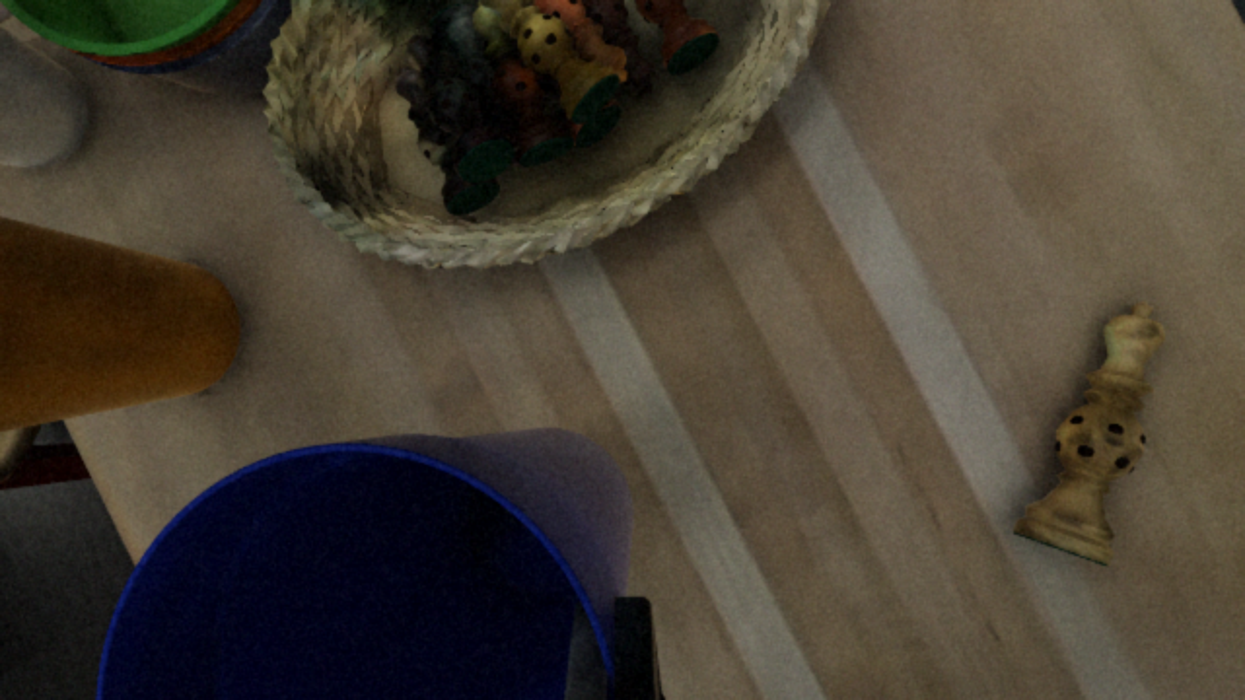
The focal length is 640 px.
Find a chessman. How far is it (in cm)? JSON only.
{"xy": [586, 92], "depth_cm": 25.2}
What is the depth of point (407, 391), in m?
0.313
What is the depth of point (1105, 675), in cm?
29.3
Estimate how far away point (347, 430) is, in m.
0.315
